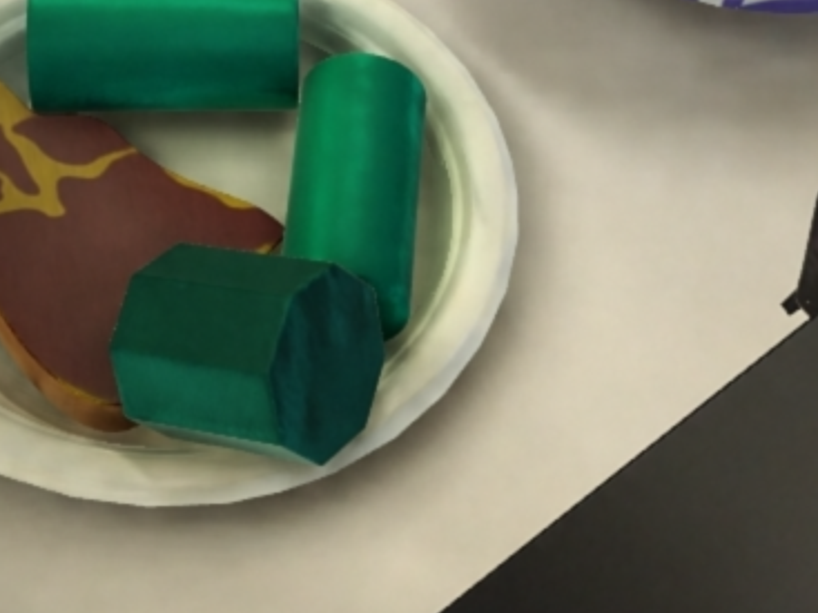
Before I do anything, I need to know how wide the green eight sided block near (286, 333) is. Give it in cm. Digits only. 5.4
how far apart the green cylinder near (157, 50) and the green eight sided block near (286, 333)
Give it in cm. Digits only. 9.7
